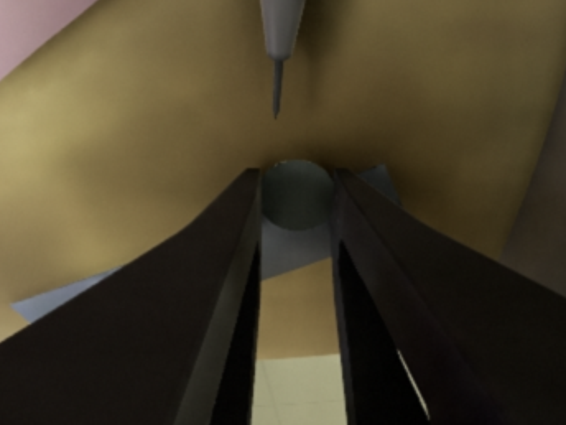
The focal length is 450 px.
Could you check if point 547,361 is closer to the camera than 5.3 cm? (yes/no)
Yes
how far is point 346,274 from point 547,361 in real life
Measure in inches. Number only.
2
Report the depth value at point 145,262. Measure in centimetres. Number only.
5
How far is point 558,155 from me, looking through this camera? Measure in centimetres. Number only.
8
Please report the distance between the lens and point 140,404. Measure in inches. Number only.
1
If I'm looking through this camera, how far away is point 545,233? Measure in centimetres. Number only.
9
